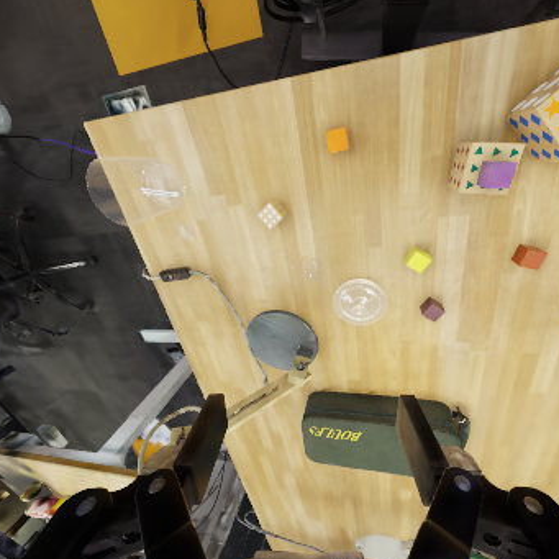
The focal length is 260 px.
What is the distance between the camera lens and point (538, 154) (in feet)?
0.88

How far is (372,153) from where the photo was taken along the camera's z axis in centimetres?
34.5

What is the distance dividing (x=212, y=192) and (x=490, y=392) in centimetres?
62.0

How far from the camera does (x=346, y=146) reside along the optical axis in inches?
13.00

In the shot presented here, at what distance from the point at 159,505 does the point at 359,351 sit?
0.47 m

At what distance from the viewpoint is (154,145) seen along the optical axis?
0.45 meters

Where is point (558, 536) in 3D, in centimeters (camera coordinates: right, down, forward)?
(7.7, 7.0, 6.0)

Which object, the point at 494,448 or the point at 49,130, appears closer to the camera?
the point at 494,448

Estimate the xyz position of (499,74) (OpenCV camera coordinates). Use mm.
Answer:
(255, -234, 266)

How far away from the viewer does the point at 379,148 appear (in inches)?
13.36

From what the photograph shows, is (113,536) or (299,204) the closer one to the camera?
(113,536)

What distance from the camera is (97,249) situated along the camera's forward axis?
5.415ft

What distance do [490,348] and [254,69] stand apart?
1.15m

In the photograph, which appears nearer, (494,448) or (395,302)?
(395,302)

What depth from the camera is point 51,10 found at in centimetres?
114.9

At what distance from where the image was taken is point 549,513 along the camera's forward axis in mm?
65

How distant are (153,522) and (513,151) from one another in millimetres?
396
